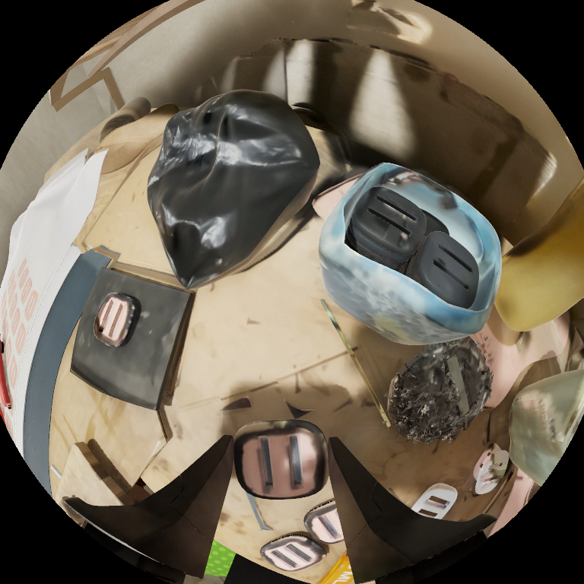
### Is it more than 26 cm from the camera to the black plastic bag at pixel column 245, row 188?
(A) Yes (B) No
B

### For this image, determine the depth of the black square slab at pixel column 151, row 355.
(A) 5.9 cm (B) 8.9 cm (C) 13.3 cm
C

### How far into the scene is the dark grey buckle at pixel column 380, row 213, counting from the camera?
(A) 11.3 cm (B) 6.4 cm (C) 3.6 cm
A

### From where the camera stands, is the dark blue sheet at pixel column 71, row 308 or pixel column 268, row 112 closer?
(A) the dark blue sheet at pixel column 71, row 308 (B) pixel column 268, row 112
B

